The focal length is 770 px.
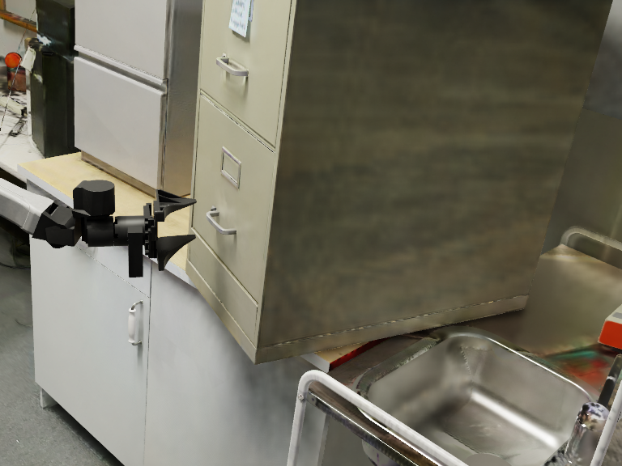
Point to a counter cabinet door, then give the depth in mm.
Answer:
(112, 332), 2147 mm

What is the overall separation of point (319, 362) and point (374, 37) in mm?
648

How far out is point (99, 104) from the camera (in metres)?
2.160

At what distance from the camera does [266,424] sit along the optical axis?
1.764m

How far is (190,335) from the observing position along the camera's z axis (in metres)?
1.888

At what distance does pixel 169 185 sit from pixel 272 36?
36.17 inches

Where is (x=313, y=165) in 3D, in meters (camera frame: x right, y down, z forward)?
(0.005, -0.119, 1.359)

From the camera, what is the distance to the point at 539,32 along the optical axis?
147.8 cm

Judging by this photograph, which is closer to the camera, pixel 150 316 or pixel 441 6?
pixel 441 6

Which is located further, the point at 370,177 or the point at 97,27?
the point at 97,27

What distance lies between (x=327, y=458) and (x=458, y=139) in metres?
0.748

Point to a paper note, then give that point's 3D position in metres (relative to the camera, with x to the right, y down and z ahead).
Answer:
[240, 23], at (-0.125, -0.371, 1.371)

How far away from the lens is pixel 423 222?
1.550 meters

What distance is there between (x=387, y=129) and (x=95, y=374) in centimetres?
132.0

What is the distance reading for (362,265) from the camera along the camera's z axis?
1.521 metres

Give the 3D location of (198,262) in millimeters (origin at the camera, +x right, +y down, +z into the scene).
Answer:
(-247, 65, 1708)

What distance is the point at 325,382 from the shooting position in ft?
4.592

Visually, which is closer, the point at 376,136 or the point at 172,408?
the point at 376,136

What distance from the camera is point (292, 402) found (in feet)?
5.518
